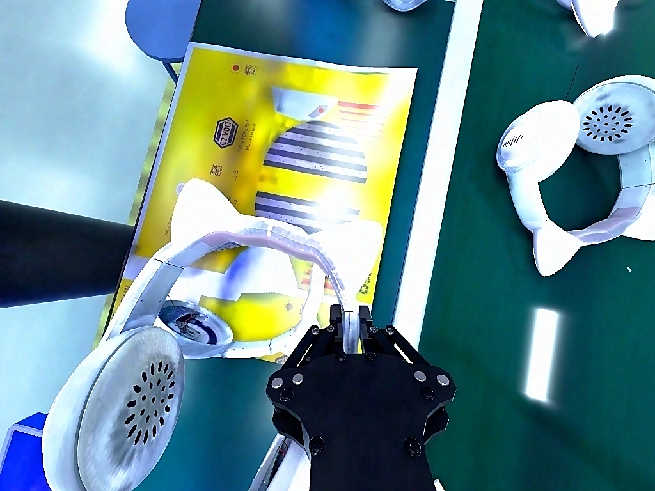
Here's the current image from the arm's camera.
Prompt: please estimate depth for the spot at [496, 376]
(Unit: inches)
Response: Around 12.2in.

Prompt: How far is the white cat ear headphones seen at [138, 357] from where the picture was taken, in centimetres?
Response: Depth: 14.9cm.

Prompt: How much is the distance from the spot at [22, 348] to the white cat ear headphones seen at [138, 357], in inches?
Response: It's about 64.5in.

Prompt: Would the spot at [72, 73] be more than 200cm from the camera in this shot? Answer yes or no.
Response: no

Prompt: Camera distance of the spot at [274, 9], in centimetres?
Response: Approximately 36.3cm.

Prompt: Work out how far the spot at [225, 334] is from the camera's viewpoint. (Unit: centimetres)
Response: Looks like 30.2cm.

